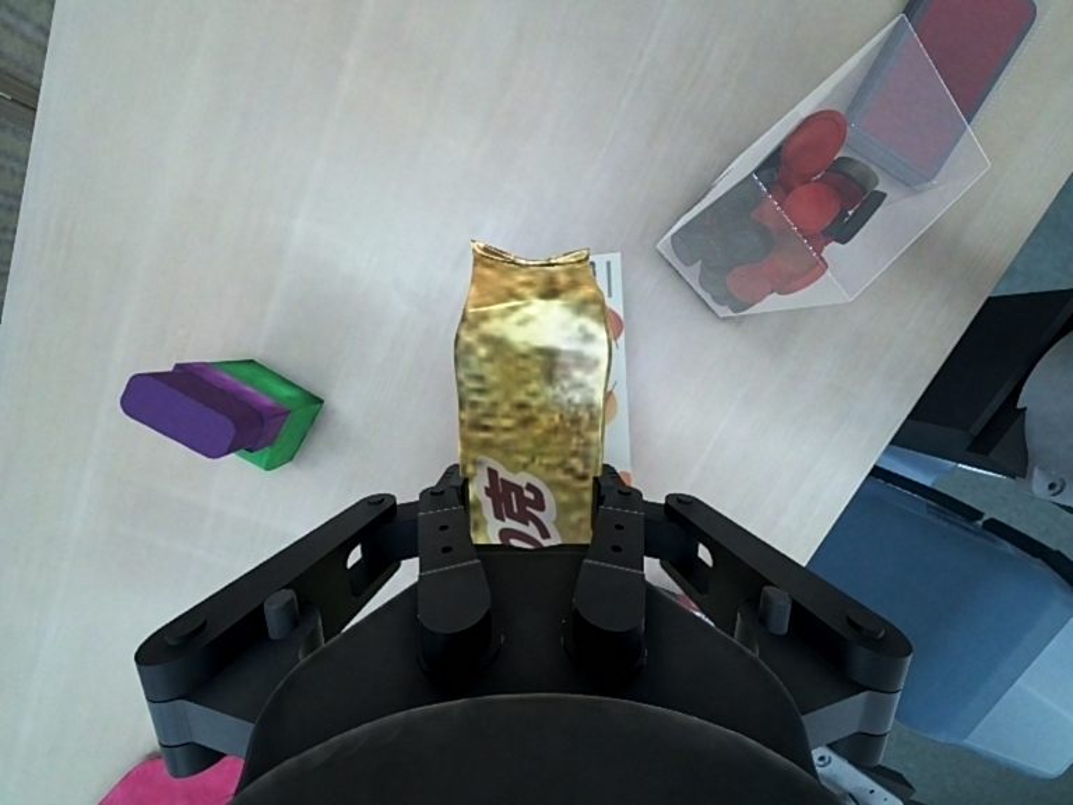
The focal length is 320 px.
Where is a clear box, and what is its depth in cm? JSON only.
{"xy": [838, 189], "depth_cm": 14.1}
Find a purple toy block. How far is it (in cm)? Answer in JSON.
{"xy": [220, 417], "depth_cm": 18.0}
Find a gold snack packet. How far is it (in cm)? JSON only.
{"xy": [521, 412], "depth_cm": 11.9}
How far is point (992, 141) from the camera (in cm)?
24.0
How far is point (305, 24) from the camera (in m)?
0.211
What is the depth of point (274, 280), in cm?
24.0
